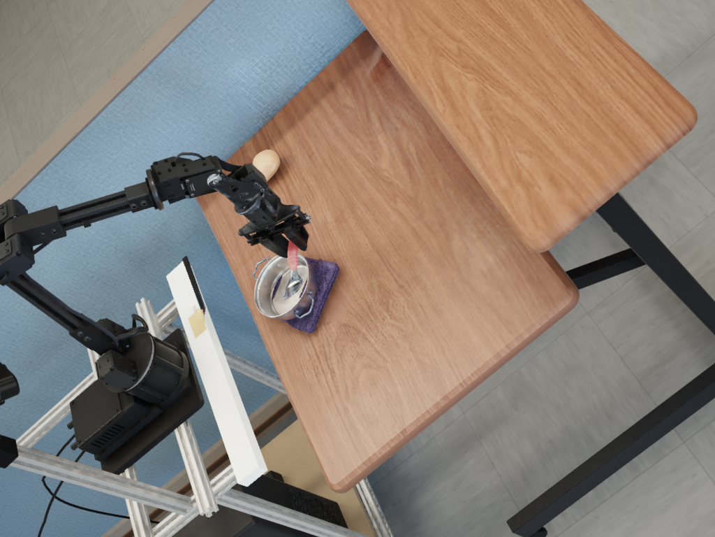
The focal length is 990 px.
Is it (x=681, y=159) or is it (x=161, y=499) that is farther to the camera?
(x=681, y=159)

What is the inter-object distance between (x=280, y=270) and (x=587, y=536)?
715 millimetres

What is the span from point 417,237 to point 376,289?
0.291ft

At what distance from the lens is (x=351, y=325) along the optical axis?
4.353ft

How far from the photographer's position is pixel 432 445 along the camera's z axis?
6.286 feet

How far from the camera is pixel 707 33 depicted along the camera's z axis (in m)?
1.908

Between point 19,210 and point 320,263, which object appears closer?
point 19,210

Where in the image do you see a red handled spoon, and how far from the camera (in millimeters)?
(297, 281), 1290 millimeters

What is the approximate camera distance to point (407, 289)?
4.244ft

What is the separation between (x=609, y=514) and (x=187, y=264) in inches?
32.02

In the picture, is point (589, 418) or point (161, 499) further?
point (589, 418)

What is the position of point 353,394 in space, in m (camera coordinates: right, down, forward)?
(-0.005, 0.163, 1.279)

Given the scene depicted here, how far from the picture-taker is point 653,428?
61.96 inches

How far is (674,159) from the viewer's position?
1846mm

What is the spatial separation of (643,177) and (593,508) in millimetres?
627

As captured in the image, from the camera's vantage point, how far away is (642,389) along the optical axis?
5.599ft

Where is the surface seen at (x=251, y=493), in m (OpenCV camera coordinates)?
(-0.169, 0.359, 1.577)

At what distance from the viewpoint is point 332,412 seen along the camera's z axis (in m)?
1.288
